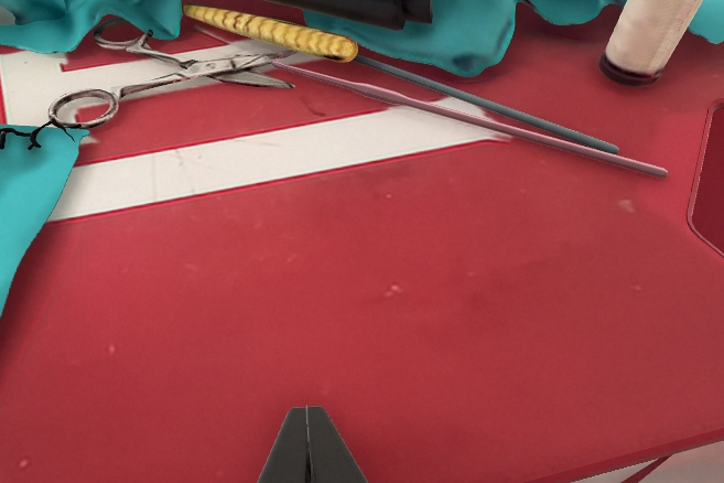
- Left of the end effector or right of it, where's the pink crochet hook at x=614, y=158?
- The answer is right.
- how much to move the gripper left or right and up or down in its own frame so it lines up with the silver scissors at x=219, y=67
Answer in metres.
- Move the gripper 0.027 m to the left and 0.053 m up.
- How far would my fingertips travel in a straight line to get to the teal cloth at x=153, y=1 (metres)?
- Distance is 0.179 m.
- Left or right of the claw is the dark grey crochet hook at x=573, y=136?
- Right, as far as I can tell.
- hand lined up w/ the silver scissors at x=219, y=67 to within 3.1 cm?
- nope
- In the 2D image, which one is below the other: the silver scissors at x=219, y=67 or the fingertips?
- The fingertips appear below the silver scissors at x=219, y=67 in the 2D image.
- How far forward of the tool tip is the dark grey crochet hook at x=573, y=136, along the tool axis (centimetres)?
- 8.1 cm.
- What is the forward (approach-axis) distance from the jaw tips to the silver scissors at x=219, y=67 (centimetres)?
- Around 12.4 cm to go.
